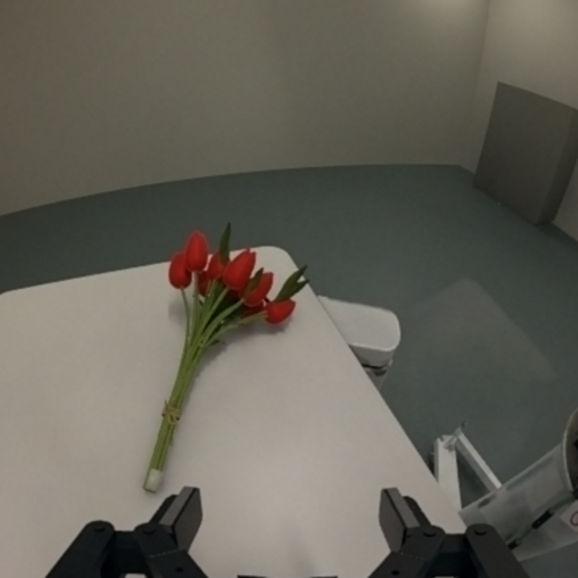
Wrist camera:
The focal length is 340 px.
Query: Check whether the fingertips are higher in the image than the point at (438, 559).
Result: yes
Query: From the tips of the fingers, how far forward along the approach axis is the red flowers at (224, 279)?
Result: 24.8 cm
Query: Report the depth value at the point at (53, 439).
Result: 28.4 cm
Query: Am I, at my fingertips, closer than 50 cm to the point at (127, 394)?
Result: yes
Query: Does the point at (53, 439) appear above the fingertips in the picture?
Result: yes
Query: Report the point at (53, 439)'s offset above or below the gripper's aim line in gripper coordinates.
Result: down by 6.7 cm
